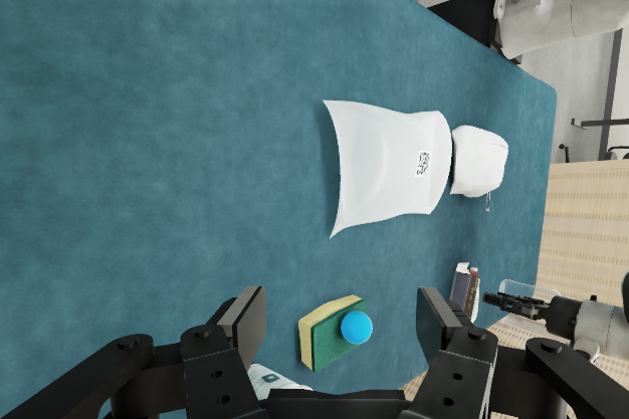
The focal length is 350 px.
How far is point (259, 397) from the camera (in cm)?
38.5
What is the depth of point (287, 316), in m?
0.478
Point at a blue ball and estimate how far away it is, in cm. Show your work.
Location: (352, 324)
Edge pixels: (340, 327), (372, 327)
Size in pixels = 372 − 340 = 32 px
Actual size ≈ 4.5 cm
Depth = focal length × actual size / size in pixels = 350 × 4.5 / 32 = 49.2 cm
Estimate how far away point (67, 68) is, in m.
0.285
